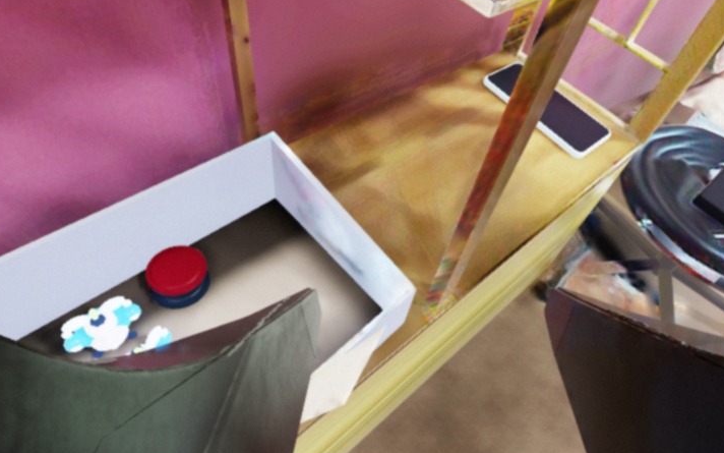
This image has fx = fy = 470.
dist the animal figurine seen at (115,316) to the black phone seen at (583,127) (meters): 0.54
real distance the spot at pixel (634,408) to the spot at pixel (220,275) (meters): 0.37
more remote of the black phone seen at (583,127) and the animal figurine seen at (115,316): black phone
larger camera distance the spot at pixel (220,275) or the spot at pixel (700,166): spot at pixel (700,166)
front-most of the spot at pixel (142,291), the spot at pixel (634,408): spot at pixel (634,408)
depth at the spot at pixel (157,434) (meters): 0.06
lens-to-spot at pixel (131,297) distance (meters): 0.40
